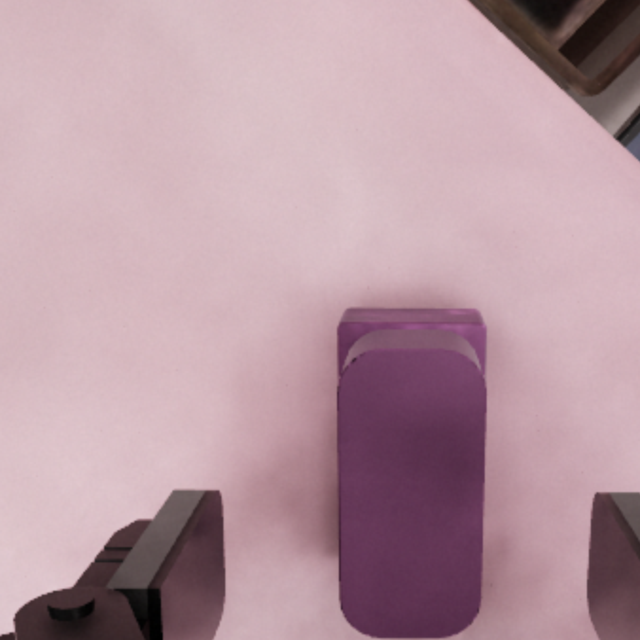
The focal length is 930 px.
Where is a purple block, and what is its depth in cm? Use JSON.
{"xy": [428, 481], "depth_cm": 18.0}
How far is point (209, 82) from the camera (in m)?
0.200
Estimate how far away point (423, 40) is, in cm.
19.9
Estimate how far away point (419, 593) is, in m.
0.185
